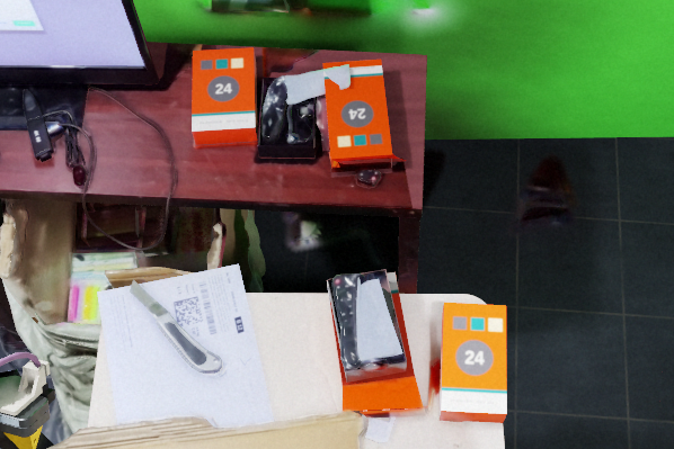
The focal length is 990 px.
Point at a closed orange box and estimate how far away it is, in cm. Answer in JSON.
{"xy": [231, 98], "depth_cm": 166.1}
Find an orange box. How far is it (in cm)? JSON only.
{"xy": [484, 329], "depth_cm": 143.6}
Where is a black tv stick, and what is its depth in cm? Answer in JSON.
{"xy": [33, 113], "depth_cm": 165.4}
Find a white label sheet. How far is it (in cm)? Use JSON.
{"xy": [141, 370], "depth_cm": 143.4}
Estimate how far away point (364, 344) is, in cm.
135.5
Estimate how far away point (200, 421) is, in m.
1.38
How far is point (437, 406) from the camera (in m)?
1.43
